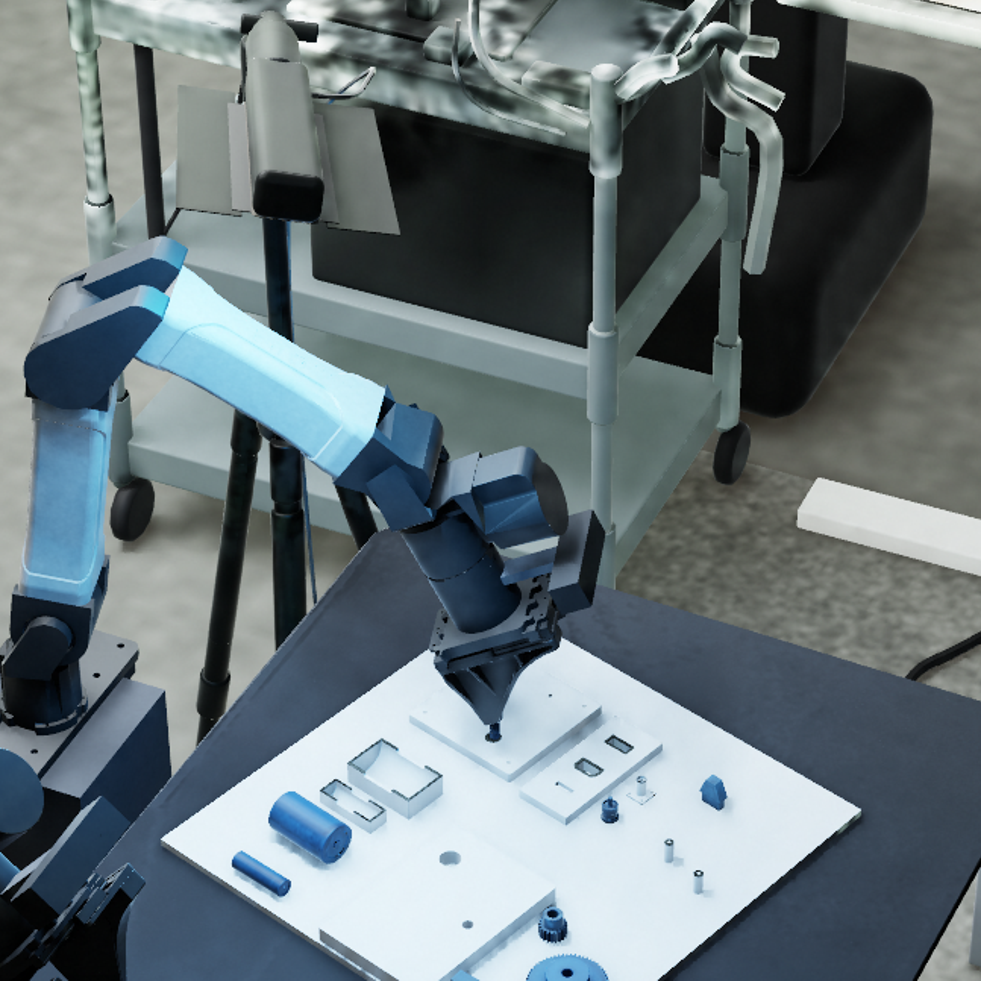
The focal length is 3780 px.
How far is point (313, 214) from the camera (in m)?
2.404
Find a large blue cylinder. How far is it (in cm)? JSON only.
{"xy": [290, 819], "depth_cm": 289.2}
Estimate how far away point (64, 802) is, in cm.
296.9
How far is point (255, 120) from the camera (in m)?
2.547
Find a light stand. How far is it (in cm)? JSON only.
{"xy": [267, 159], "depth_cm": 242.5}
